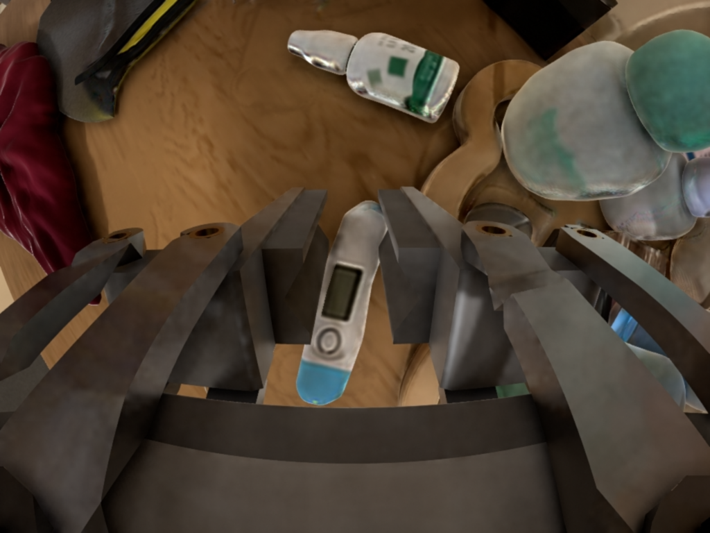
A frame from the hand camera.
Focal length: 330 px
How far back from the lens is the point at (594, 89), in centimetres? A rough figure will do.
From the lens, the point at (594, 89) is about 7 centimetres away.

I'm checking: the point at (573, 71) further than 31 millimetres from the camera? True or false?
True

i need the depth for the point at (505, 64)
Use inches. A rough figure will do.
The point at (505, 64) is at a depth of 5 inches.

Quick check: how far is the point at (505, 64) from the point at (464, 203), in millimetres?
From the point at (505, 64) to the point at (464, 203) it is 76 millimetres.

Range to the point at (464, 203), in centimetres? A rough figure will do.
From the viewpoint of this photo, the point at (464, 203) is 15 centimetres away.

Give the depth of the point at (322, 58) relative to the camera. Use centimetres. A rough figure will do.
The point at (322, 58) is at a depth of 12 centimetres.

